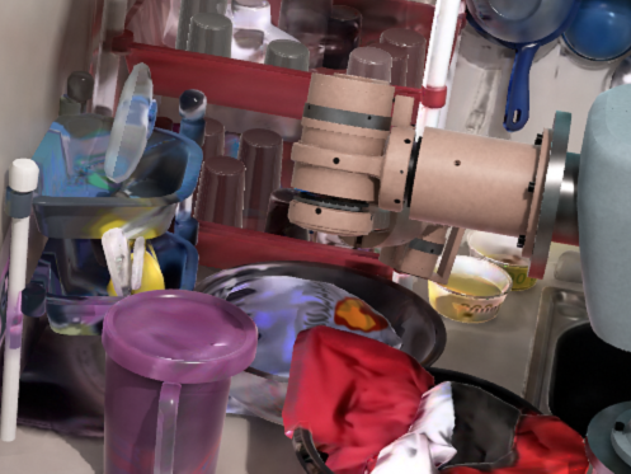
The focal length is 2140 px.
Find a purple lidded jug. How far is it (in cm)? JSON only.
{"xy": [135, 323], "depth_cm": 229.8}
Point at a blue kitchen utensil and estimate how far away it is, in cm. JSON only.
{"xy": [519, 10], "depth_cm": 269.1}
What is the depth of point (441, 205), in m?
2.08
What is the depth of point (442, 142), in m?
2.09
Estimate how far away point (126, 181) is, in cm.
248.9
